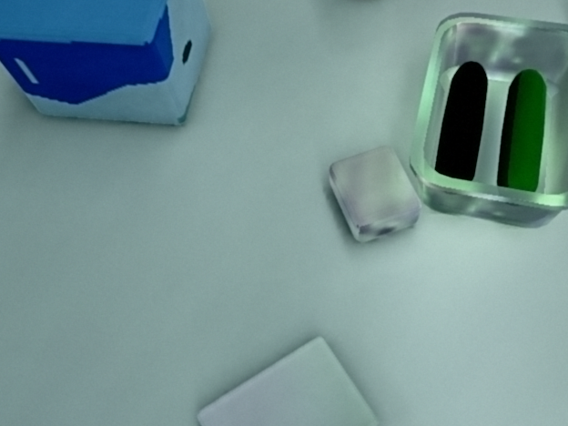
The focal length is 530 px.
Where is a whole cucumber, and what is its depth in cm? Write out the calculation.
Pixel: (520, 144)
Endpoints: (502, 127), (544, 132)
Size in pixels = √((544 - 502)² + (132 - 127)²) = 42 px
Real size ≈ 3.4 cm
Depth = focal length · real size / size in pixels = 530 · 3.4 / 42 = 42.9 cm
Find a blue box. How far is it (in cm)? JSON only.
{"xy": [124, 6], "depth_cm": 42.4}
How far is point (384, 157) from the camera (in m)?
0.45
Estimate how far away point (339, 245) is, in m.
0.45
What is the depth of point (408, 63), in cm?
52.9
